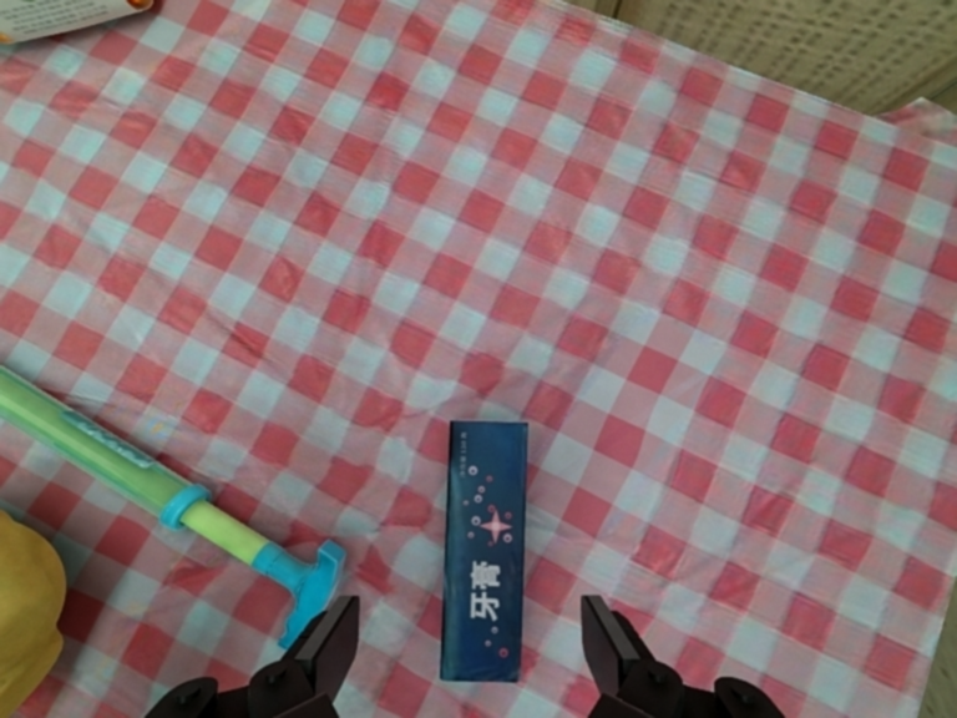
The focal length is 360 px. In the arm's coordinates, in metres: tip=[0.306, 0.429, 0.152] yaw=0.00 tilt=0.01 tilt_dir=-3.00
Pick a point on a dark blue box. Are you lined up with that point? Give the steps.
Dark blue box: pixel (486, 505)
Spot straight below the gripper: (474, 530)
Gap right in the image ≈ 0.007 m
Gap up in the image ≈ 0.015 m
Image right, in the arm's axes = (cos(yaw), sin(yaw)) = (cos(0.00), sin(0.00)) = (1.000, 0.000)
Image up, in the arm's axes = (-sin(yaw), cos(yaw)) = (0.000, 1.000)
Move = gap right × image right + gap up × image up = 0.007 × (1.000, 0.000) + 0.015 × (0.000, 1.000) = (0.007, 0.015) m
New position = tip + move = (0.306, 0.429) + (0.007, 0.015) = (0.313, 0.444) m
Distance to move = √(0.007² + 0.015²) = 0.017 m
Lined up (within 0.02 m)? 0.017 < 0.02, so yes
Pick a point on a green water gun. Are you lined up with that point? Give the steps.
Green water gun: pixel (142, 480)
Spot straight below the gripper: (474, 530)
Gap right in the image ≈ -0.233 m
Gap up in the image ≈ 0.028 m
Image right, in the arm's axes = (cos(yaw), sin(yaw)) = (cos(0.00), sin(0.00)) = (1.000, 0.000)
Image up, in the arm's axes = (-sin(yaw), cos(yaw)) = (0.000, 1.000)
Move = gap right × image right + gap up × image up = -0.233 × (1.000, 0.000) + 0.028 × (0.000, 1.000) = (-0.233, 0.028) m
New position = tip + move = (0.306, 0.429) + (-0.233, 0.028) = (0.073, 0.457) m
Distance to move = √((-0.233)² + 0.028²) = 0.235 m
Lined up (within 0.02 m)? 0.235 ≥ 0.02, so no
